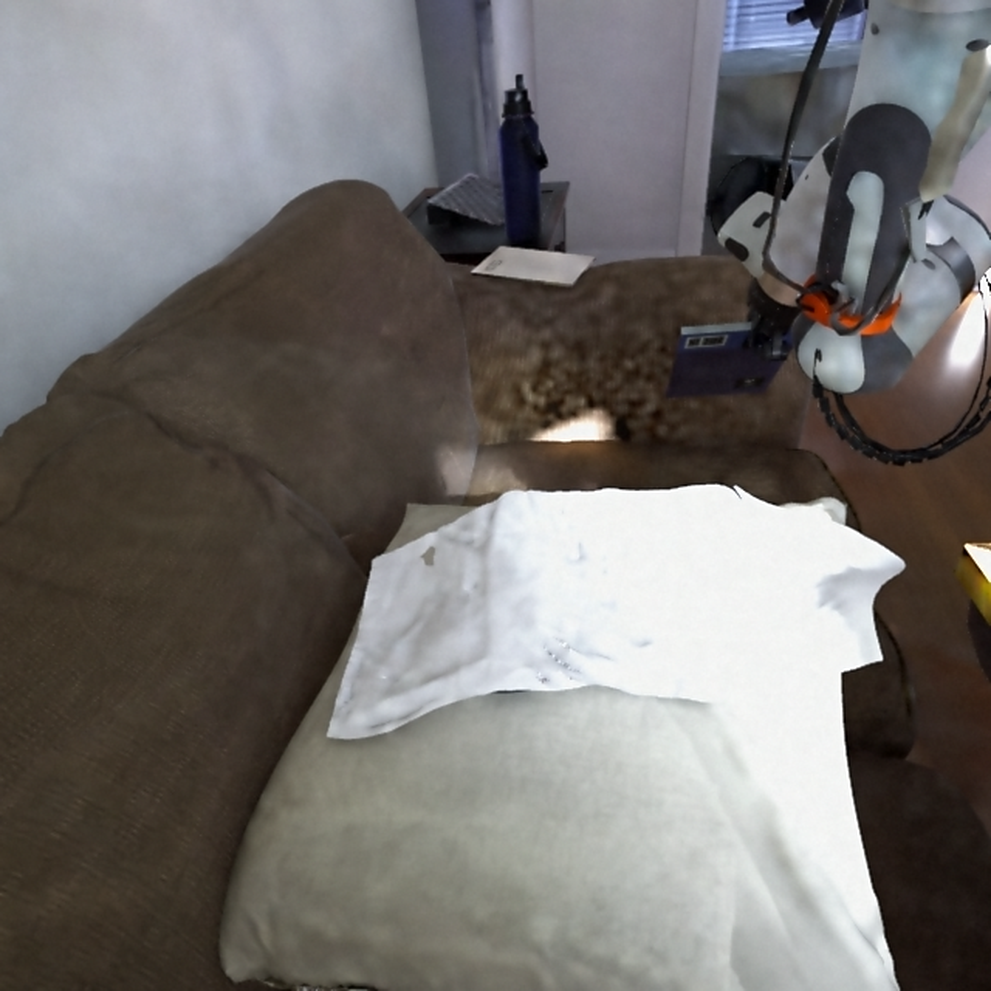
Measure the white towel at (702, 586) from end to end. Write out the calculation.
True size ≈ 40.2 cm
Opposite edges: (359, 622), (905, 565)
Size in the image = sqrt((905 - 359)^2 + (622 - 565)^2) = 549 px
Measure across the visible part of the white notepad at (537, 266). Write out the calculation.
True size ≈ 19.3 cm
Opposite edges: (483, 260), (585, 272)
Size in the image = sqrt((585 - 483)^2 + (272 - 260)^2) = 103 px
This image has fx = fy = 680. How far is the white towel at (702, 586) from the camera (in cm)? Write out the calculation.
Distance from the camera = focal length * true size / size in the image = 680 * 40.2 / 549 = 49.8 cm
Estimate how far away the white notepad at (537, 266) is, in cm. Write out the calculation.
Distance from the camera = focal length * true size / size in the image = 680 * 19.3 / 103 = 127.4 cm
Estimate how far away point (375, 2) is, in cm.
165.4
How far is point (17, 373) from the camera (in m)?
0.732
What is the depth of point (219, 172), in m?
1.067
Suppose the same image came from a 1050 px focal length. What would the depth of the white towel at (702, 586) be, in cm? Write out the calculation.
Distance from the camera = focal length * true size / size in the image = 1050 * 40.2 / 549 = 76.9 cm
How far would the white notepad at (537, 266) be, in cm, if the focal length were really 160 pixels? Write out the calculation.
Distance from the camera = focal length * true size / size in the image = 160 * 19.3 / 103 = 30.0 cm
